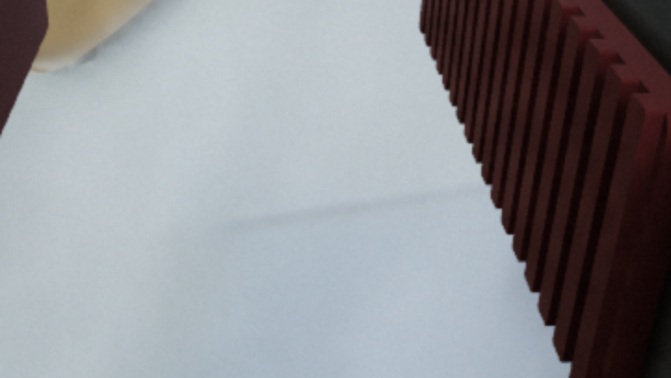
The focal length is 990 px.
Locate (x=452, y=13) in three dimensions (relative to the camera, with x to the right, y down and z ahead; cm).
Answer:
(1.2, -1.8, 10.6)

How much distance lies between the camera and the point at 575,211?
0.069 meters

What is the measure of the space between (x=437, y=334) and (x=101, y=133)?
0.097 metres

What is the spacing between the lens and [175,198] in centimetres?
24.3

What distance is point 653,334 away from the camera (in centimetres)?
6.3

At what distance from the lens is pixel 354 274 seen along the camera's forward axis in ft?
0.813

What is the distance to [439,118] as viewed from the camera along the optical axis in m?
0.249

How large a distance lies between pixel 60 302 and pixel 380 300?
79mm

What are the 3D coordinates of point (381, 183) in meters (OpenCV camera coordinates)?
(0.011, -0.001, 0.248)

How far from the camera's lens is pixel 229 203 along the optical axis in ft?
0.802

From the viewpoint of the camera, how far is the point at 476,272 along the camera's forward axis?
0.250 m

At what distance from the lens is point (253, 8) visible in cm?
24.4

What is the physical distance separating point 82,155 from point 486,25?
0.167 meters

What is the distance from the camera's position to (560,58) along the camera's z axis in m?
0.072

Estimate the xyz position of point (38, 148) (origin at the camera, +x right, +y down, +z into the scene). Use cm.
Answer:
(-7.3, -1.0, 24.0)

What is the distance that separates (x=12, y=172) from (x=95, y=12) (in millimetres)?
45
